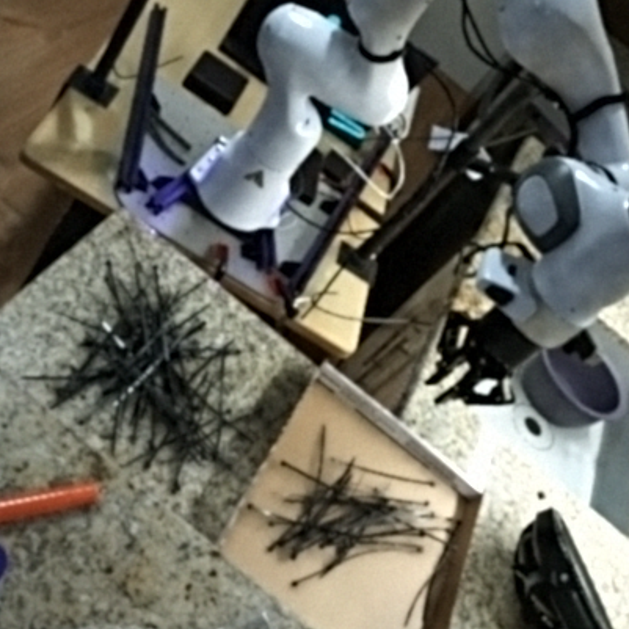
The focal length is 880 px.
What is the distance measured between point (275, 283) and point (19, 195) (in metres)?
1.170

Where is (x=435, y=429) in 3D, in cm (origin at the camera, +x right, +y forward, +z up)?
(20.0, 150.2, -19.1)

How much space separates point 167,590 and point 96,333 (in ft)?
1.376

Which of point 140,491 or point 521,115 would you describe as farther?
point 521,115

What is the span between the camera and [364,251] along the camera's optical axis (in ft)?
5.791

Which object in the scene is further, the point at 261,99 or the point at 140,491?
the point at 261,99

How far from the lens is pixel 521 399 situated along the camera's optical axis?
6.364ft

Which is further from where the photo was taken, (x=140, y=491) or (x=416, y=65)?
(x=416, y=65)

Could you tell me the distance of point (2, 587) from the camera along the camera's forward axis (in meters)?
0.841

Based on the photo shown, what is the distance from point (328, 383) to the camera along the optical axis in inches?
55.22

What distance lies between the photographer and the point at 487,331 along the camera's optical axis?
3.409 feet

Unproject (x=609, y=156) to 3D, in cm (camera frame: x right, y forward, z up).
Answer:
(34.4, 105.9, 18.6)

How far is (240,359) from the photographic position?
4.419ft

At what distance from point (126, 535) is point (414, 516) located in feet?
1.795

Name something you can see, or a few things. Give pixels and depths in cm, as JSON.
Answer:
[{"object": "black plastic straps", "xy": [152, 363], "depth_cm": 122.1}]

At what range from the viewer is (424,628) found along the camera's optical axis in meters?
1.248

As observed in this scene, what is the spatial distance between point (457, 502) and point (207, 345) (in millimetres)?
474

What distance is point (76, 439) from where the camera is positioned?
0.976m
